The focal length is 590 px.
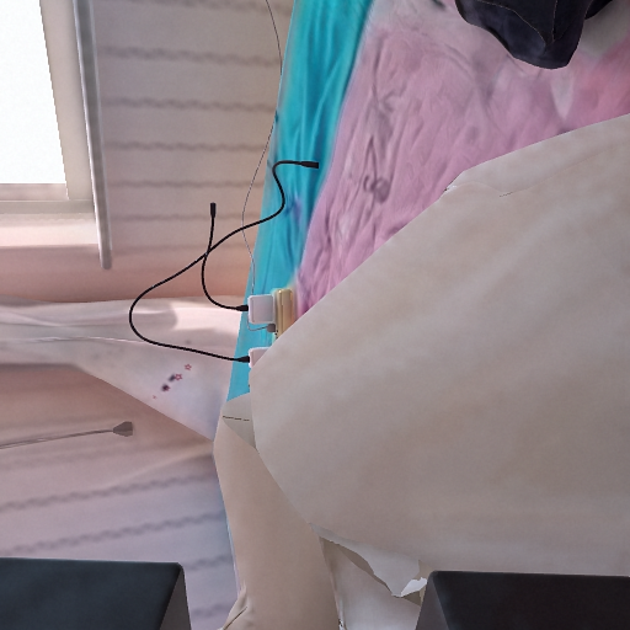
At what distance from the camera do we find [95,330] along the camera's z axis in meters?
1.656

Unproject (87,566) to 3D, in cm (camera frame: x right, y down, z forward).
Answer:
(-1.8, 2.0, 4.6)

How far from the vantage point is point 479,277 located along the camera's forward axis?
121 millimetres

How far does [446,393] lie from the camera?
0.107m

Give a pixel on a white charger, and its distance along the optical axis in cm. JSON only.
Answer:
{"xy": [249, 359], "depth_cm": 94.1}

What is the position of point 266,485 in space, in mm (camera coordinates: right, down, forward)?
(-10, 33, 115)

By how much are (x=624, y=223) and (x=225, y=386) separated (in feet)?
5.342

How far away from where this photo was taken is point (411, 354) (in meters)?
0.116

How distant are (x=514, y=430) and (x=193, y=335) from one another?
1716 millimetres

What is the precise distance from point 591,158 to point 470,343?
0.184ft

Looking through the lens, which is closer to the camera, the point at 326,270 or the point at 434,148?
the point at 434,148

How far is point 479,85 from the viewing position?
424 mm

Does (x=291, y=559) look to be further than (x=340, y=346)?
No

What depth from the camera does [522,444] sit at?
0.324ft

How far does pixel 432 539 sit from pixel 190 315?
1.692m

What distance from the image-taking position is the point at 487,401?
10.4 cm

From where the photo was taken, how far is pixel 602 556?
0.088 metres

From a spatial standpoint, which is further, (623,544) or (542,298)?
(542,298)
